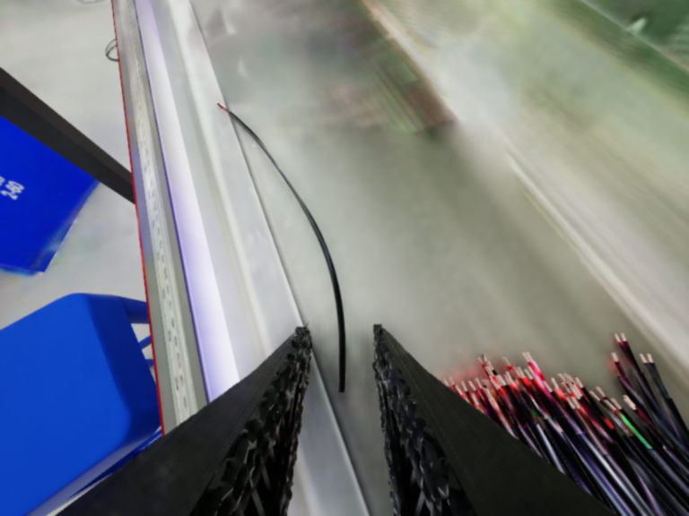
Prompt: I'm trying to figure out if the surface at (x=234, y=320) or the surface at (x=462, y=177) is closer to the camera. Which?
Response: I'd say the surface at (x=234, y=320).

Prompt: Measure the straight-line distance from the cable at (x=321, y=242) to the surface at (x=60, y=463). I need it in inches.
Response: They're about 20 in apart.

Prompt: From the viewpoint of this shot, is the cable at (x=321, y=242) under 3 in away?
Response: no

